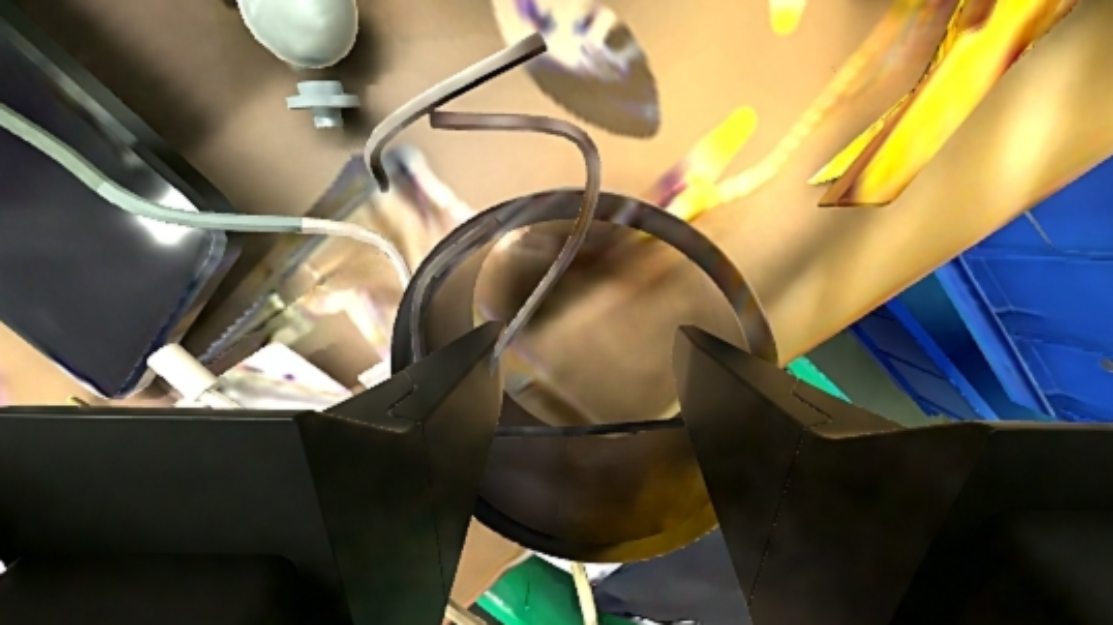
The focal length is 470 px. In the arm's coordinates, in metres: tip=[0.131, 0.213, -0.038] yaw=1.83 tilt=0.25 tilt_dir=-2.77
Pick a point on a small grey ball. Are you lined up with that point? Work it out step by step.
Small grey ball: pixel (298, 25)
Going straight down, the gripper lands at: (591, 315)
Error right in the picture ~ -0.073 m
Error up in the picture ~ 0.072 m
Picture right, in the arm's axes = (cos(yaw), sin(yaw)) = (cos(1.83), sin(1.83)) = (-0.256, 0.967)
Picture up, in the arm's axes = (-sin(yaw), cos(yaw)) = (-0.967, -0.256)
Move = error right * picture right + error up * picture up = -0.073 * (-0.256, 0.967) + 0.072 * (-0.967, -0.256) = (-0.051, -0.089) m
New position = tip + move = (0.131, 0.213) + (-0.051, -0.089) = (0.080, 0.124) m
Length of the move = sqrt((-0.051)**2 + (-0.089)**2) = 0.103 m
Lined up (within 0.02 m)? 0.103 >= 0.02, so no
